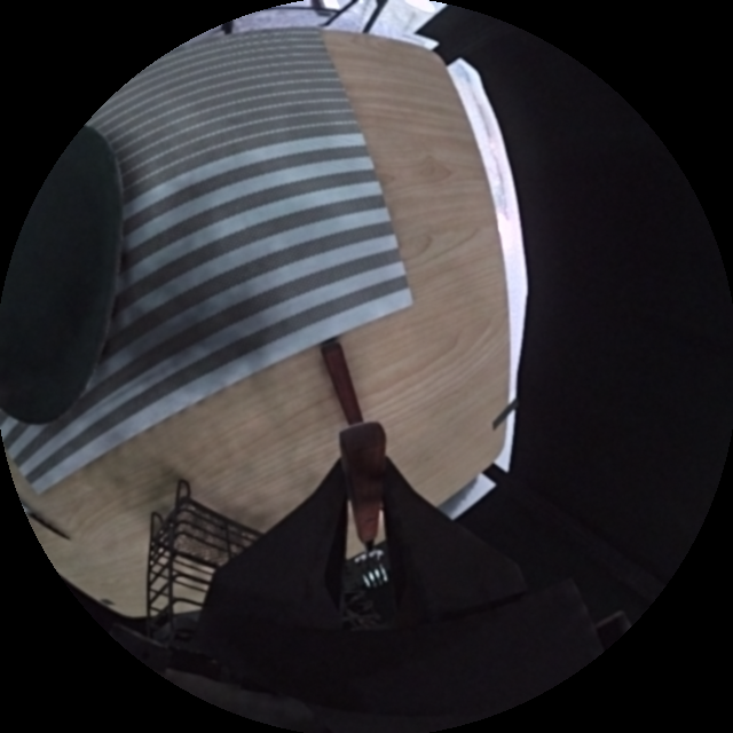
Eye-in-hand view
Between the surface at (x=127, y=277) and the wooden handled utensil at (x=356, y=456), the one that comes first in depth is the wooden handled utensil at (x=356, y=456).
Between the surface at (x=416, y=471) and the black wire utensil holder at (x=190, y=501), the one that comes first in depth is the black wire utensil holder at (x=190, y=501).
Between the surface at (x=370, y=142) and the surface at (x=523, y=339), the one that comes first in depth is the surface at (x=370, y=142).
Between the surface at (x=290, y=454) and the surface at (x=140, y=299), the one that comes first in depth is the surface at (x=140, y=299).
